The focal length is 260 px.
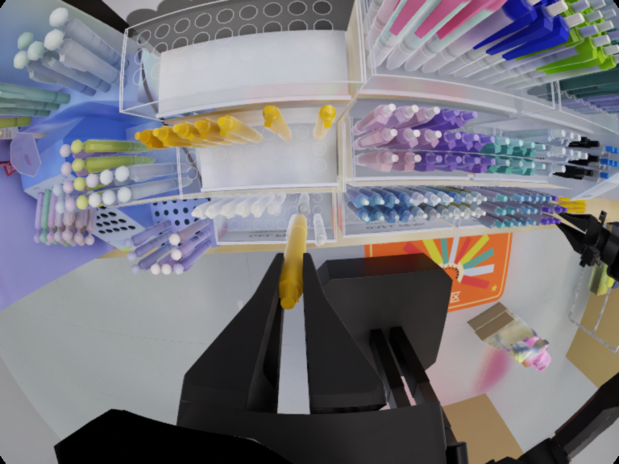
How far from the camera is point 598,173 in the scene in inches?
6.54

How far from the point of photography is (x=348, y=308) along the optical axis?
104.3 cm

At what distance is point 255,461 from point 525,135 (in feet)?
1.027

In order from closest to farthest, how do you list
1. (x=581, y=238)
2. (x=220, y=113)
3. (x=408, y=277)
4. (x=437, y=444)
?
1. (x=437, y=444)
2. (x=220, y=113)
3. (x=581, y=238)
4. (x=408, y=277)

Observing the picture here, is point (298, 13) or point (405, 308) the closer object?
point (298, 13)

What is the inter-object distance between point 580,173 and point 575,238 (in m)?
0.267

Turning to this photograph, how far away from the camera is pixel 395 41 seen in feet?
0.396

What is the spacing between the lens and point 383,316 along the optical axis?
1056 mm

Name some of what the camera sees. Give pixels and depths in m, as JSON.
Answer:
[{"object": "mauve ballpoint pen", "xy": [383, 160], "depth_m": 0.169}, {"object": "yellow pen", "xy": [293, 286], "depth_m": 0.105}, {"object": "white round topped pen", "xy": [81, 58], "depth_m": 0.096}]

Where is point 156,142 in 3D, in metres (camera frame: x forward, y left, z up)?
(0.172, 0.118, 0.069)

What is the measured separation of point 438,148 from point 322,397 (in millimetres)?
193

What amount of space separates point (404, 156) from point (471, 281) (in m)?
1.464

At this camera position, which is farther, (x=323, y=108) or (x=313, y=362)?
(x=323, y=108)

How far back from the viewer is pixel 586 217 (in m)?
0.299

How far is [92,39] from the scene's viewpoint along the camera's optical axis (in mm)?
100

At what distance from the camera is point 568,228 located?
0.338 m

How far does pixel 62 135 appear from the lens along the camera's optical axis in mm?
182

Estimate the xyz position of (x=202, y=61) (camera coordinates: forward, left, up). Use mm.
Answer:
(178, 90, 144)
